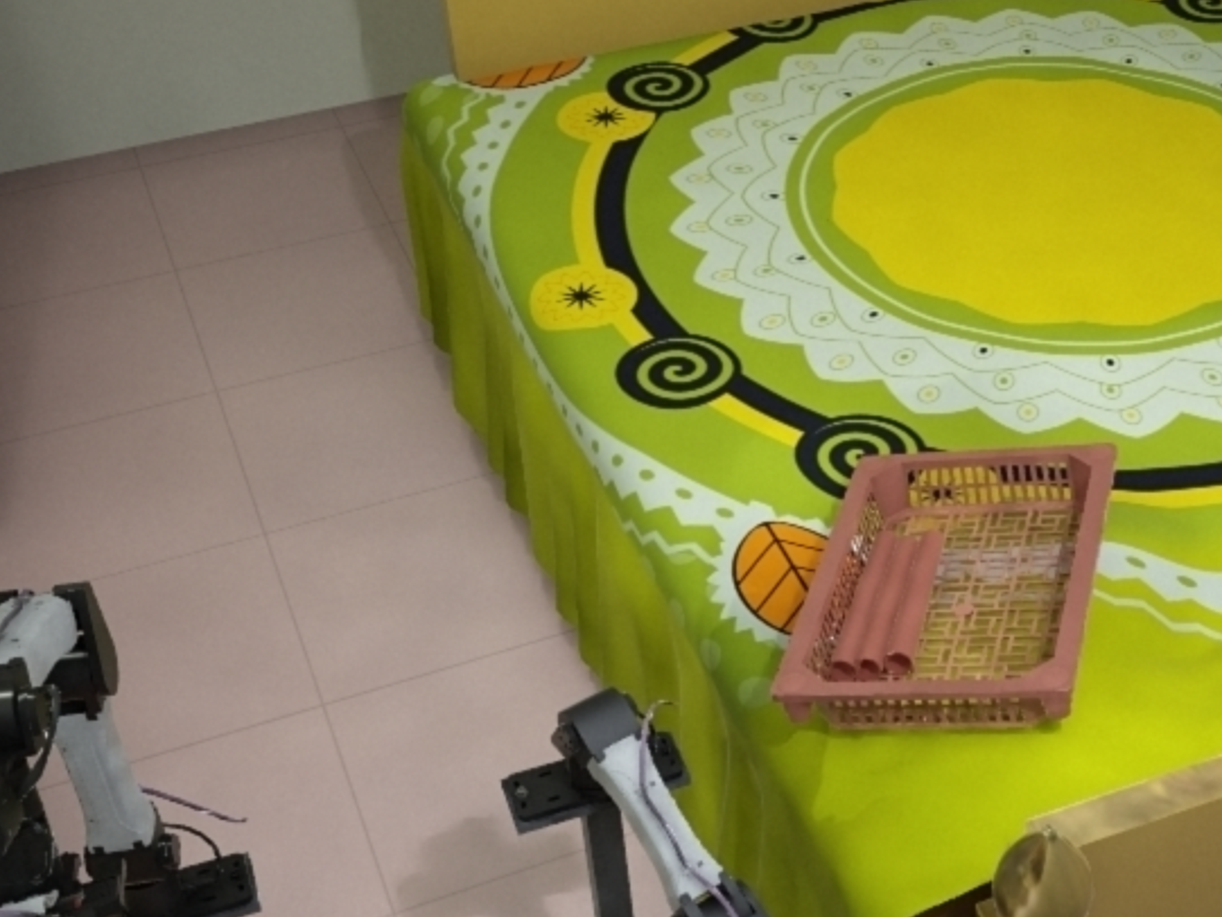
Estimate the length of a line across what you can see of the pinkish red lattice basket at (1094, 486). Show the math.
Actual size: about 35.6 cm
Opposite edges: (810, 586), (1093, 586)
Size in pixels = 1093 - 810 = 283 px
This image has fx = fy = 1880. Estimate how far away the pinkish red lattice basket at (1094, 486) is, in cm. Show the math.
Depth = focal length * actual size / size in pixels = 1880 * 35.6 / 283 = 236.5 cm
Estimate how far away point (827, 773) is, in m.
2.237
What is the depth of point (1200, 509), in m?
2.611
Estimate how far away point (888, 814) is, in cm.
218.0
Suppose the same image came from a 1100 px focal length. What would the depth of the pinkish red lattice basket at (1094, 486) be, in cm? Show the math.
Depth = focal length * actual size / size in pixels = 1100 * 35.6 / 283 = 138.4 cm
